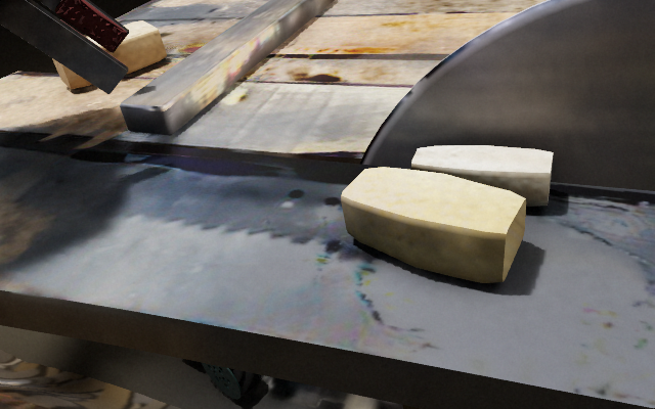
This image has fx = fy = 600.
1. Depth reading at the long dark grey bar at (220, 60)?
It's 42.8 cm away.
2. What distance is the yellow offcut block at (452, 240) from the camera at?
About 23.1 cm from the camera.
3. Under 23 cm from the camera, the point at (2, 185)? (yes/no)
No.
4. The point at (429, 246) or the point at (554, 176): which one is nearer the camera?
The point at (429, 246) is closer.
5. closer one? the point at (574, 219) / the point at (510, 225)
Going with the point at (510, 225).
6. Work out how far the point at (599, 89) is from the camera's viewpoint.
26.0 cm.
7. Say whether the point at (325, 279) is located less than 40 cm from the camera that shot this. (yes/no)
Yes.
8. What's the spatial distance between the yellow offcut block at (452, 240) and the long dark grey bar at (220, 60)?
I'd say 26.1 cm.
